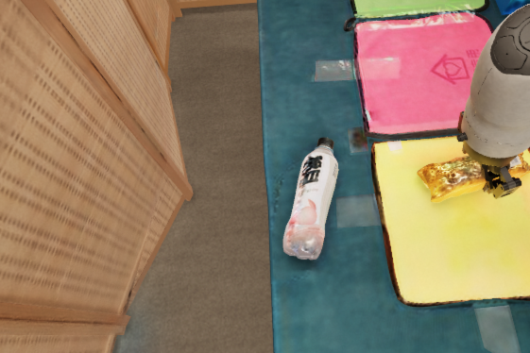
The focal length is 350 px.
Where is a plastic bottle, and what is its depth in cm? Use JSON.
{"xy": [302, 232], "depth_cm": 53.4}
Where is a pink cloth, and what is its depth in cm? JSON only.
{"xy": [421, 94], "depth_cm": 69.7}
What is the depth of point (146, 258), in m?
1.235
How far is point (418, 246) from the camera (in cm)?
58.3
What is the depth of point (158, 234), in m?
1.259
